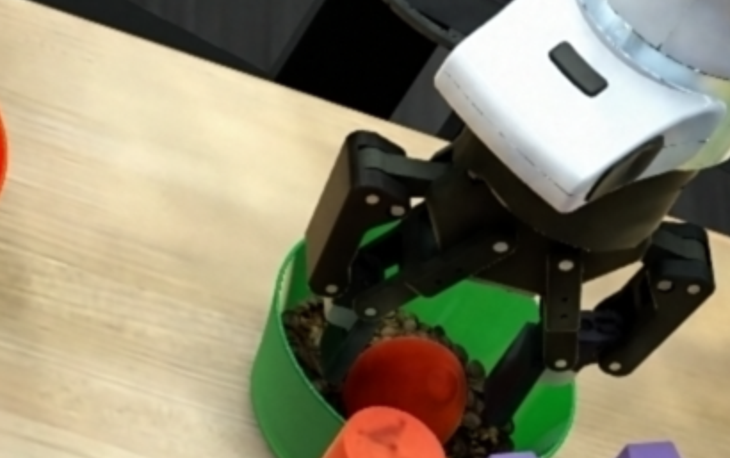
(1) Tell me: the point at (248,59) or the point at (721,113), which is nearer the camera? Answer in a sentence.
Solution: Between the point at (248,59) and the point at (721,113), the lens is nearest to the point at (721,113).
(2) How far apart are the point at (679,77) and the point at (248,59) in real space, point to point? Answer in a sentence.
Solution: The distance of the point at (679,77) from the point at (248,59) is about 6.0 feet.
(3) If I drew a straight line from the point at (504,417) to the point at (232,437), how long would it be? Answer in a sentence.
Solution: A string stretched from the point at (504,417) to the point at (232,437) would measure 0.3 feet.
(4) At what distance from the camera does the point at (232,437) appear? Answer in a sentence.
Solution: Relative to the camera, the point at (232,437) sits at a depth of 5.6 feet.
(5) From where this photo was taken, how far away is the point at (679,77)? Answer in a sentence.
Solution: The point at (679,77) lies at roughly 5.0 feet from the camera.
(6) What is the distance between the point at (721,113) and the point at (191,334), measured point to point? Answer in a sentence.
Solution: The segment joining the point at (721,113) and the point at (191,334) has a length of 0.9 feet.
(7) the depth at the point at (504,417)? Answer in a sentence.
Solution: The camera sees the point at (504,417) at a depth of 5.6 feet.
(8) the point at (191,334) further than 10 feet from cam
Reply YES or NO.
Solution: NO
